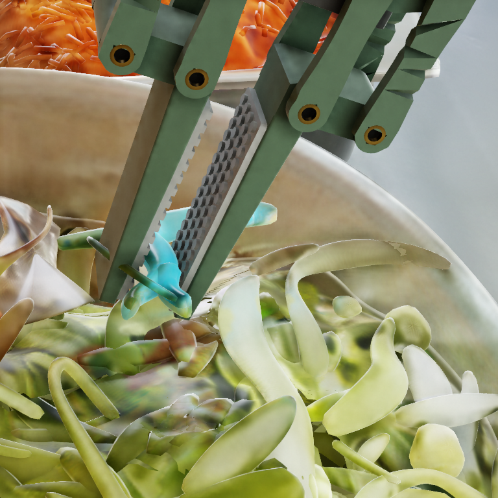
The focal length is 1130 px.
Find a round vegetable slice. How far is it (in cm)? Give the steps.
Position in the image: (438, 441)
Edge pixels: (413, 443), (463, 454)
Apparent size = sqrt((463 - 413)^2 + (454 - 443)^2) = 51 px
Actual size: about 1.7 cm
Distance from the camera = focal length * actual size / apparent size = 1130 * 1.7 / 51 = 37.7 cm
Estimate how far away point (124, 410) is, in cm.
36.0
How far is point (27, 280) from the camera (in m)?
0.411
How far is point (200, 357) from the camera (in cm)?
38.3
